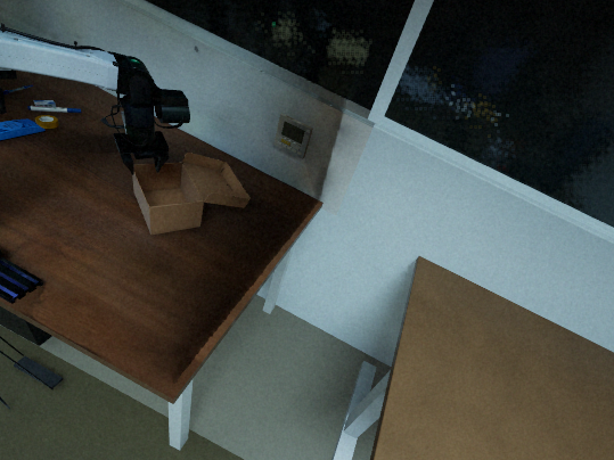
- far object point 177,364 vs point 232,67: point 232,67
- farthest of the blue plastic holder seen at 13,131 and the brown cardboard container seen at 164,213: the blue plastic holder
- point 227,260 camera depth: 95.4 cm
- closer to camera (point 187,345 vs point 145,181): point 187,345
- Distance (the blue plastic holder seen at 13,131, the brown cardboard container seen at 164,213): 58.0 cm
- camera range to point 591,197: 87.6 cm
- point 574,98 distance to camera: 77.7 cm
